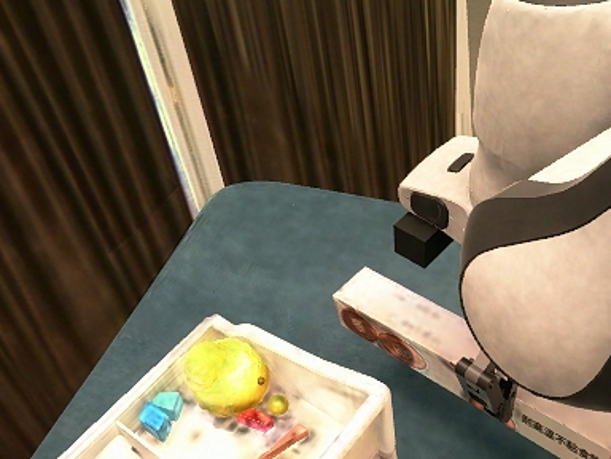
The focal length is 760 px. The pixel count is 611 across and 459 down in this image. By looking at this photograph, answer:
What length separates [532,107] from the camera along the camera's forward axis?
0.36 m

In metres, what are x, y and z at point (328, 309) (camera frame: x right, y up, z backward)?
(0.024, -0.084, -0.799)

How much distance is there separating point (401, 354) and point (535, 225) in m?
0.37

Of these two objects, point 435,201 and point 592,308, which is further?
point 435,201

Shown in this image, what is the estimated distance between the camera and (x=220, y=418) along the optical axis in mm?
492

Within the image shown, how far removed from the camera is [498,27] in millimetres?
356

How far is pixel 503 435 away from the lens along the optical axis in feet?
2.18

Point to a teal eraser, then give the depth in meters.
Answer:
(171,407), 0.486 meters

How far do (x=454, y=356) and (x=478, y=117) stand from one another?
9.79 inches

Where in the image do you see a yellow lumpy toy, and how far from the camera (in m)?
[210,375], 0.467 m

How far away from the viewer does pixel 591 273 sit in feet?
0.85

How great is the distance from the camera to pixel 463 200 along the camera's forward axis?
1.464ft

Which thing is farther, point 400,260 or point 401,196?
point 400,260

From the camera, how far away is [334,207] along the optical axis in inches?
36.05

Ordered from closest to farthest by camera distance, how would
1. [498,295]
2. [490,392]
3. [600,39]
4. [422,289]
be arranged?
[498,295] < [600,39] < [490,392] < [422,289]

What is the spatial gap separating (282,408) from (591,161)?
26.0 cm

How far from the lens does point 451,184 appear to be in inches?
18.26

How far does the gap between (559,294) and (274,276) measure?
58.9cm

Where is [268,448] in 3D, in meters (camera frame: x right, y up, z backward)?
(-0.023, -0.135, -0.472)
